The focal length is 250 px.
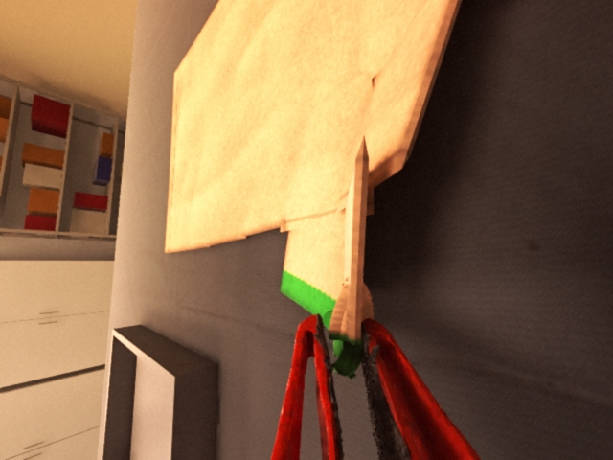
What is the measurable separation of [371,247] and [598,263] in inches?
3.21

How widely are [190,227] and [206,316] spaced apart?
10.8cm

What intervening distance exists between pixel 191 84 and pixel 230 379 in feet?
1.20

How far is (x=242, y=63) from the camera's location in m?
0.25

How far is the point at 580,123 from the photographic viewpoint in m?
0.09

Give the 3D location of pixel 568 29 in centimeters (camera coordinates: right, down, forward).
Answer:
(9.4, -7.2, 9.1)

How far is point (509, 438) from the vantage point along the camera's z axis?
9.2 centimetres

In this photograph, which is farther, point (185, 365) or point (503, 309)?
point (185, 365)

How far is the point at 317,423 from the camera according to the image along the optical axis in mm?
154

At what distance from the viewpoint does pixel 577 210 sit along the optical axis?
0.09 metres

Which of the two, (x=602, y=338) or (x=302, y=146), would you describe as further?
(x=302, y=146)

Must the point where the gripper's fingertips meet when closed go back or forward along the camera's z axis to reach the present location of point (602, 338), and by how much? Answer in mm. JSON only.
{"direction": "back", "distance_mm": 19}

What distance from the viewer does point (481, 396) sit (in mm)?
99

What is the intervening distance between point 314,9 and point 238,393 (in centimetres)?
30.4

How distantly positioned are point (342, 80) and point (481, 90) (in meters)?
0.08

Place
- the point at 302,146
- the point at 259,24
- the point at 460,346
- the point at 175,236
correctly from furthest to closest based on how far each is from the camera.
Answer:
the point at 175,236 > the point at 259,24 > the point at 302,146 > the point at 460,346

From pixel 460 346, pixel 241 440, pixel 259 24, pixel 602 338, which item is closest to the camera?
pixel 602 338

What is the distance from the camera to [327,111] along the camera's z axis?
159 millimetres

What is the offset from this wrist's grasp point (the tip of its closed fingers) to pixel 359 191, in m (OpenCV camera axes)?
(0.003, -0.053, -0.021)

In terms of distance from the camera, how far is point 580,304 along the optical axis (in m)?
0.08

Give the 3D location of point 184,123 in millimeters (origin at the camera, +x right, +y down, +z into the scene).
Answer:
(-170, -149, 355)

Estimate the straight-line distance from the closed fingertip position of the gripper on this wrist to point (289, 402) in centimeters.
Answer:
4.4

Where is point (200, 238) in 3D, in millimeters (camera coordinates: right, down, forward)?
(-118, 9, 283)

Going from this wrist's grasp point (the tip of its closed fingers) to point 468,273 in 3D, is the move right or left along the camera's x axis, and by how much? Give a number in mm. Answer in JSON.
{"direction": "right", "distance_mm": 55}

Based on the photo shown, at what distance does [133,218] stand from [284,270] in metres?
0.51

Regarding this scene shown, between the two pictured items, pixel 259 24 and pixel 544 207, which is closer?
pixel 544 207

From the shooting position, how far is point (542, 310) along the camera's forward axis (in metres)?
0.09
